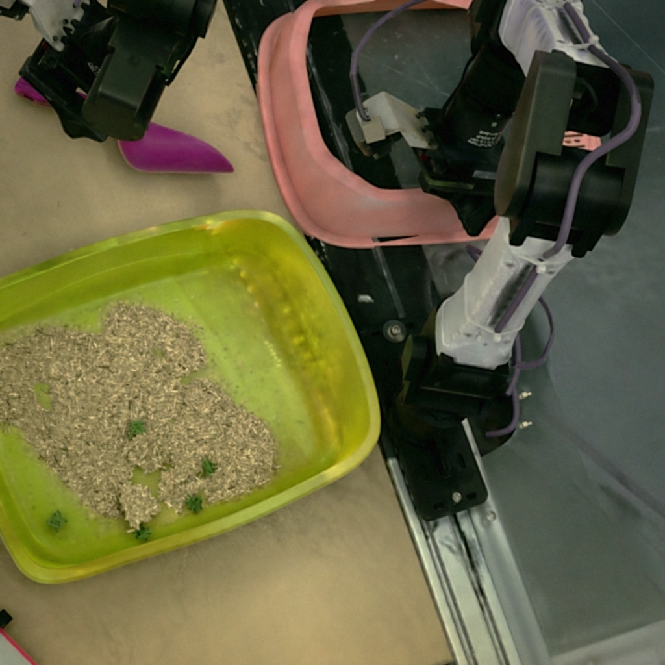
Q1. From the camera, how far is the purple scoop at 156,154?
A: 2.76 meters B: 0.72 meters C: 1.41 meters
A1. C

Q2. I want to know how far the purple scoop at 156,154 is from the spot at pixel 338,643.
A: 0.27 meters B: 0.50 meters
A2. B

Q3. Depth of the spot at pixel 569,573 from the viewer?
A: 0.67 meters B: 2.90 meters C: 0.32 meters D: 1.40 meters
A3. D

